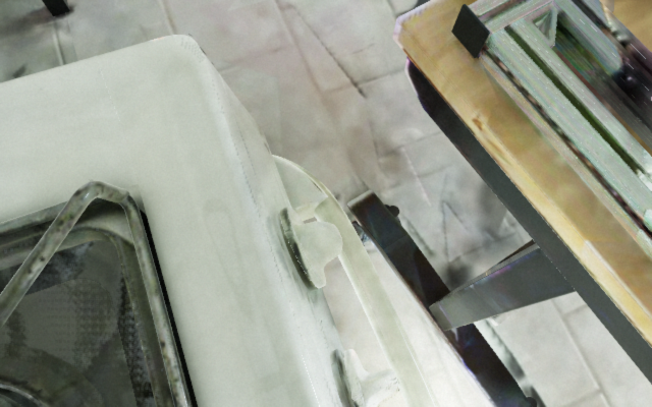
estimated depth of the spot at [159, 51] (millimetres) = 248
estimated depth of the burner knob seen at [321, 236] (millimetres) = 275
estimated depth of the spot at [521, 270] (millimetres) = 563
